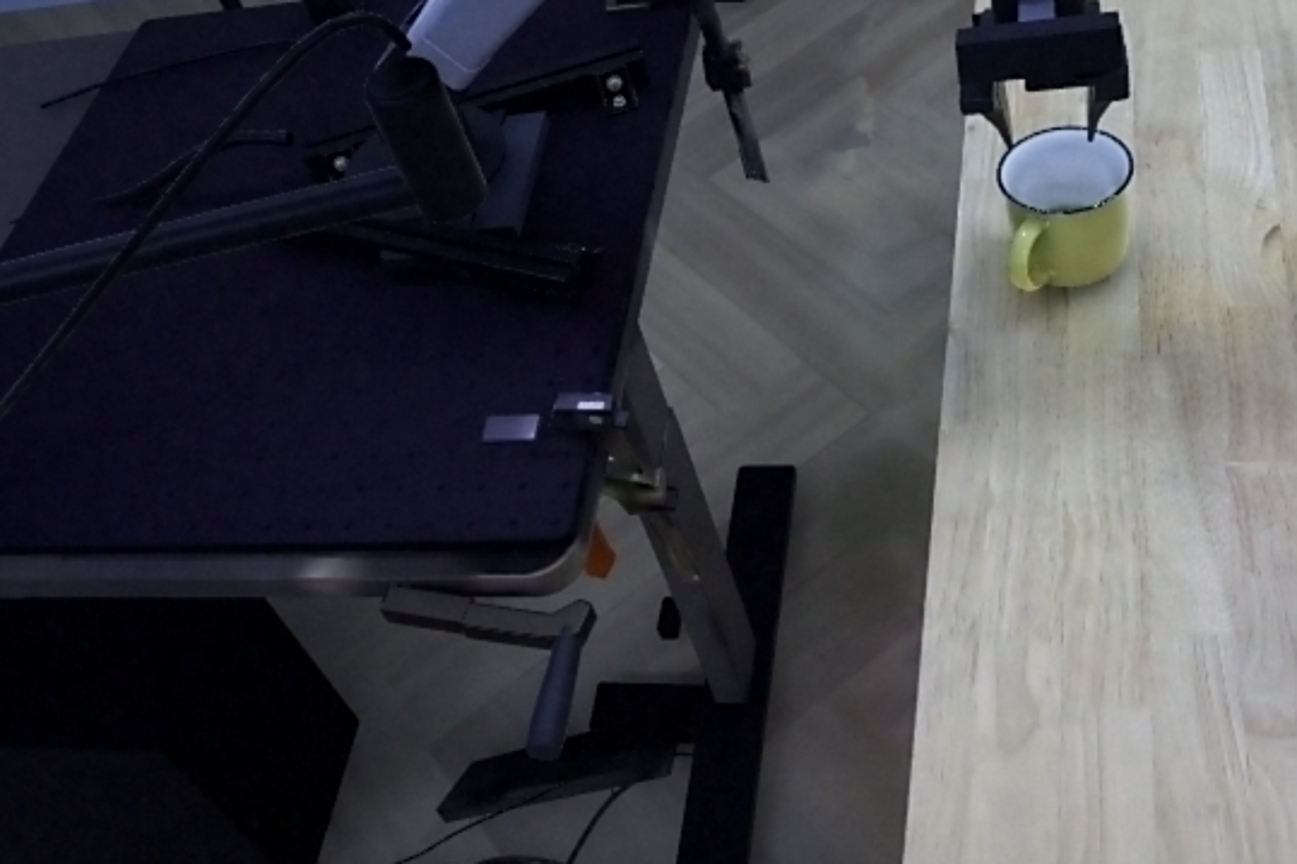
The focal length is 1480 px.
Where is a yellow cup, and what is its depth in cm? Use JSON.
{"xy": [1038, 184], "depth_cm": 113.9}
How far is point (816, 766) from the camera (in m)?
1.652
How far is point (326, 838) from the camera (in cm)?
174.0
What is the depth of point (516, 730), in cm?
177.7
